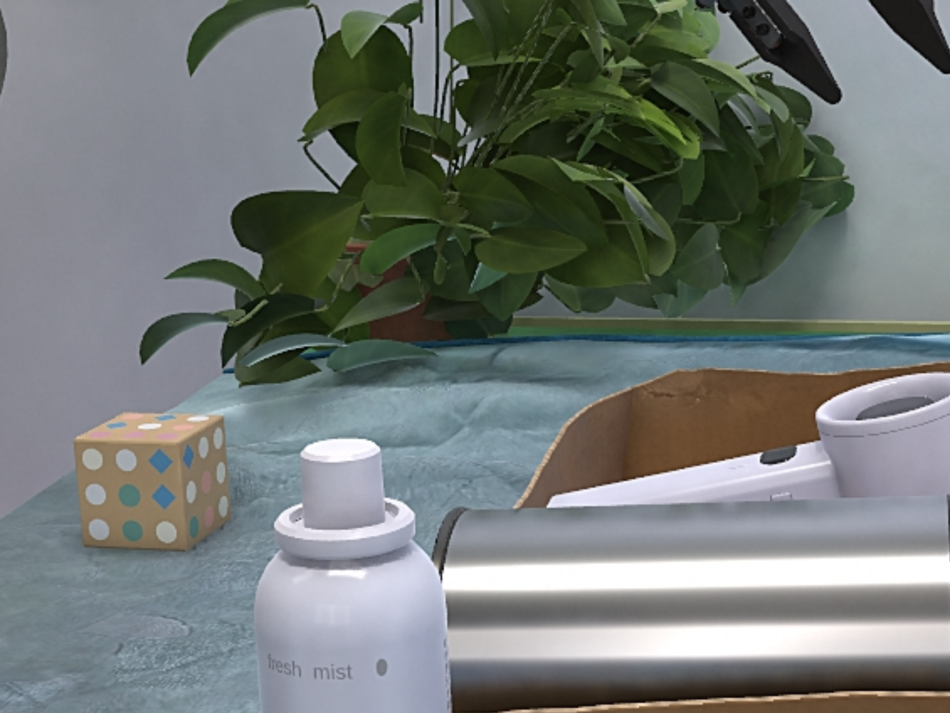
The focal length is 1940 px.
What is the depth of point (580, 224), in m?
1.113
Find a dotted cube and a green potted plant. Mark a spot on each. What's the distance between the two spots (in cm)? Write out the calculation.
Dotted cube: pixel (121, 495), depth ~ 95.8 cm
Green potted plant: pixel (606, 158), depth ~ 123.2 cm
Gap across the image ~ 31.2 cm
Depth gap = 123.2 - 95.8 = 27.4 cm
Total distance = sqrt(gap across the image**2 + depth gap**2) = sqrt(31.2**2 + 27.4**2) = 41.5 cm
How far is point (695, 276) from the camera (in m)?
1.213
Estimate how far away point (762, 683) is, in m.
0.542
